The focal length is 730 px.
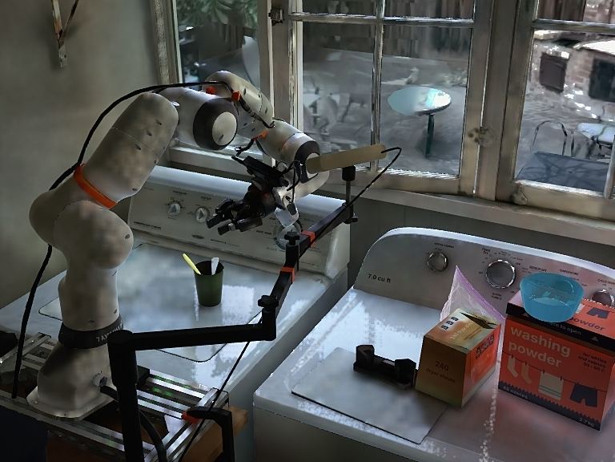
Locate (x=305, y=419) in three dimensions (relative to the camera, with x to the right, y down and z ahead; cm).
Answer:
(-0.4, 38.2, 149.5)

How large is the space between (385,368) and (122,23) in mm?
1276

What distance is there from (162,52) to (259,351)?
110.4 cm

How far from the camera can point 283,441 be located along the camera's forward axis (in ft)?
5.106

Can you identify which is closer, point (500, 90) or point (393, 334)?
point (393, 334)

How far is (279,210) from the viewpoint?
6.099 ft

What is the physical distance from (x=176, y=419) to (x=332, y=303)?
2.329 feet

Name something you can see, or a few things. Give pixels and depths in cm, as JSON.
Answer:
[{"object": "blue container", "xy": [545, 305], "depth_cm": 136.8}, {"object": "black holder", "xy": [395, 376], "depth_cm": 156.9}, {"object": "dryer knob", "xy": [498, 274], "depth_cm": 177.6}, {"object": "light grey board", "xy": [407, 423], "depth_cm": 145.7}]

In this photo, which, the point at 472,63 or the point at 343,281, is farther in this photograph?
the point at 343,281

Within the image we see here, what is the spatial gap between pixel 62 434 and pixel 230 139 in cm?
66.4

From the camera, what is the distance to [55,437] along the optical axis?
142.8 centimetres

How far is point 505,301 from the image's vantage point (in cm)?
178.4

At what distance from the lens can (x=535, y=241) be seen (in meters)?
2.014

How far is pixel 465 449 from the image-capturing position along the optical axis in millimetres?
1396

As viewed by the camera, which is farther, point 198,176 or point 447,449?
point 198,176

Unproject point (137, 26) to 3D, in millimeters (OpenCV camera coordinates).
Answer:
(-512, -613, 2210)

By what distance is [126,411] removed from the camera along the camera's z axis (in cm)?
114.8

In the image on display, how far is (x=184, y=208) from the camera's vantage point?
7.097 ft
